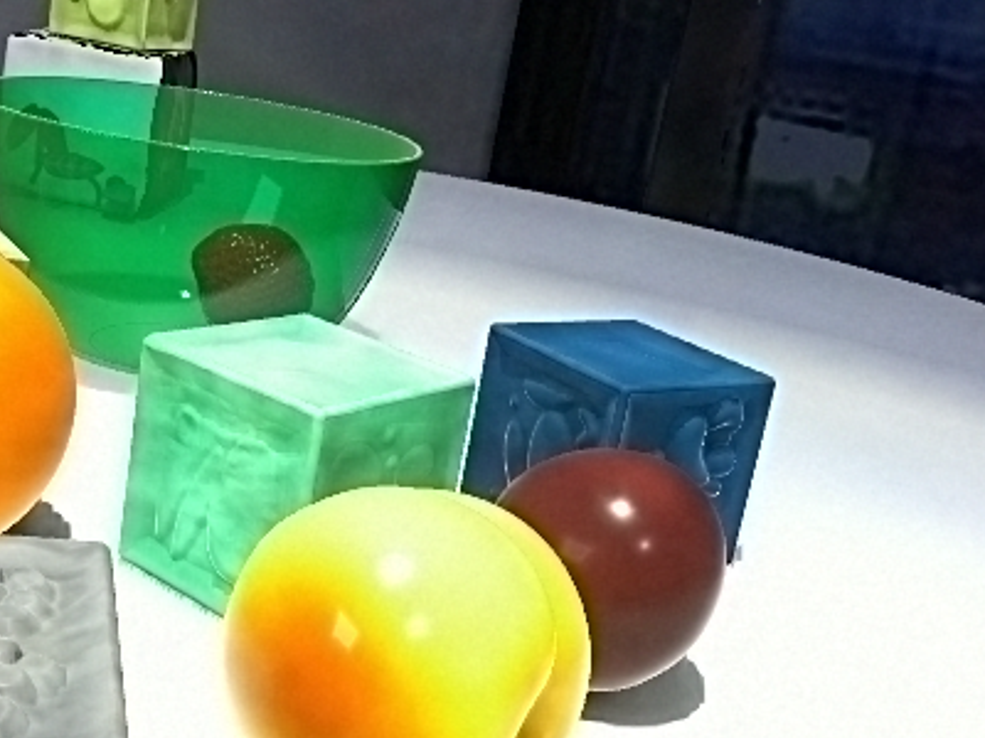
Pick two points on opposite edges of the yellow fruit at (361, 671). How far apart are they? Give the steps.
Physical size ≈ 5.9 cm
Edges: (219, 671), (590, 671)
Size in the image = 590 − 219 = 371 px
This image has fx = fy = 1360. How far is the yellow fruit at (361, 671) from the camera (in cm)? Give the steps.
Depth = focal length × physical size ÷ size in the image = 1360 × 5.9 ÷ 371 = 21.6 cm
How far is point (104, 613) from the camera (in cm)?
17.6
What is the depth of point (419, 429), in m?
0.30
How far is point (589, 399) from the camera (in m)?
0.34
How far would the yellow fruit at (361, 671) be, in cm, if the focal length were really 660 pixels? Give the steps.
Depth = focal length × physical size ÷ size in the image = 660 × 5.9 ÷ 371 = 10.5 cm
